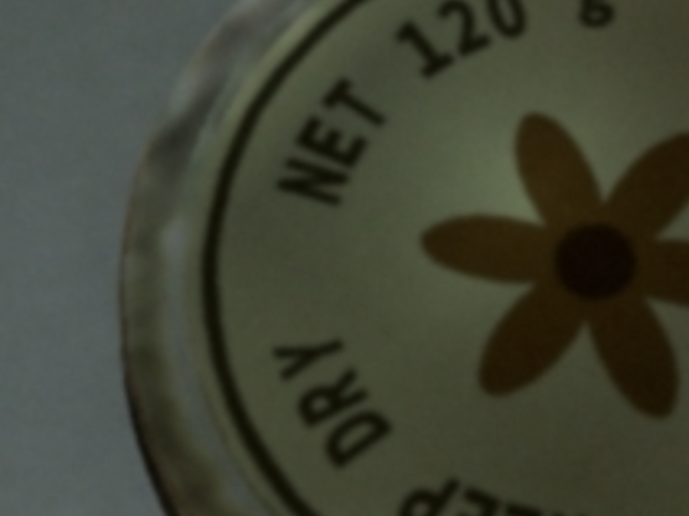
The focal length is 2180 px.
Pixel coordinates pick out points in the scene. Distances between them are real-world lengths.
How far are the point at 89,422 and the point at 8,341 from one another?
15 mm

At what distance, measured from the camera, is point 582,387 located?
157 mm

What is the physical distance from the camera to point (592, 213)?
16.2 cm

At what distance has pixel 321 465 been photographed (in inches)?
6.15

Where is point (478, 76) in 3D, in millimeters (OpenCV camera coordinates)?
(10, -14, 167)

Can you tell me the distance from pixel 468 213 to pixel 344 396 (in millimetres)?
17

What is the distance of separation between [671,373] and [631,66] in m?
0.025

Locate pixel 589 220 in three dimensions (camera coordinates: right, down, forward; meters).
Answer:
(0.018, -0.003, 0.162)

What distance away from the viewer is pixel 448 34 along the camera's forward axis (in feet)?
0.554

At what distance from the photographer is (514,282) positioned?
16.0 centimetres

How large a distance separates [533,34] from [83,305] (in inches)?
4.17

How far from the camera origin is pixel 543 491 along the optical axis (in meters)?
0.154

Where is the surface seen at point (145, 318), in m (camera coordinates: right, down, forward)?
(-0.015, 0.004, 0.161)

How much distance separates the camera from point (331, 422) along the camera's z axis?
157 millimetres

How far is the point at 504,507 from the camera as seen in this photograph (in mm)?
154

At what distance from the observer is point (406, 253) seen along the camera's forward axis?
6.38 inches
